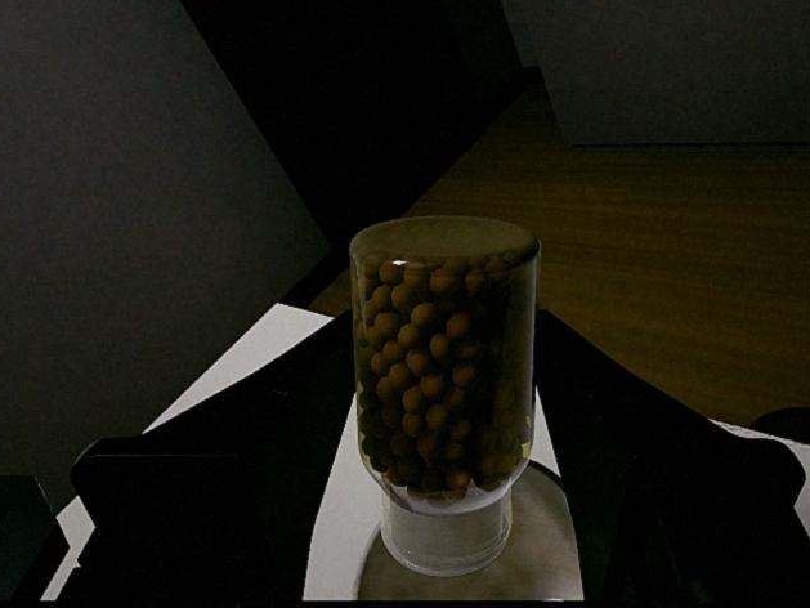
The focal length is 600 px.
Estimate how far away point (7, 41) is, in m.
1.271
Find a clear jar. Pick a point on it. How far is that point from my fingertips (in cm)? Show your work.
Where the fingertips would meet: at (453, 319), depth ≈ 16.9 cm
Clear jar: at (457, 280), depth ≈ 12.8 cm
Forward = object depth - fingertip depth = 12.8 - 16.9 = -4.1 cm
Right of the fingertips ≈ 0.1 cm
Down from the fingertips ≈ -1.4 cm
Straight-line distance = √(forward² + right² + down²) = √((-4.1)² + 0.1² + (-1.4)²) = 4.3 cm
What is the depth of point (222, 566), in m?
0.098
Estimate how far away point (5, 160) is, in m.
1.287
